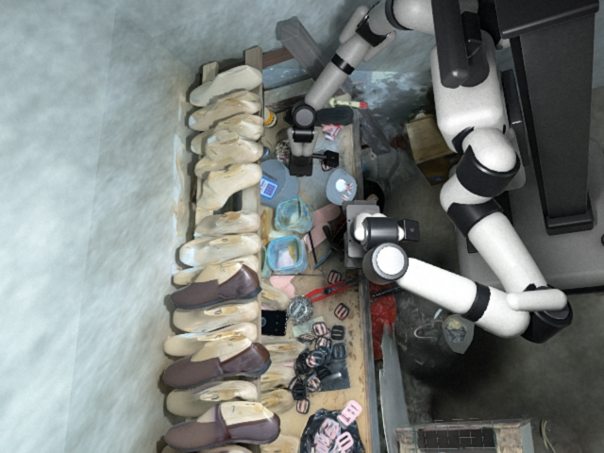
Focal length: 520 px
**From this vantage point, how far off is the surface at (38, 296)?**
1.09 m

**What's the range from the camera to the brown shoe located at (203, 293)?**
1.31 m

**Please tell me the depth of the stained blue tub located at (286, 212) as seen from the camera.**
1.65 m

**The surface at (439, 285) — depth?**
0.83 m

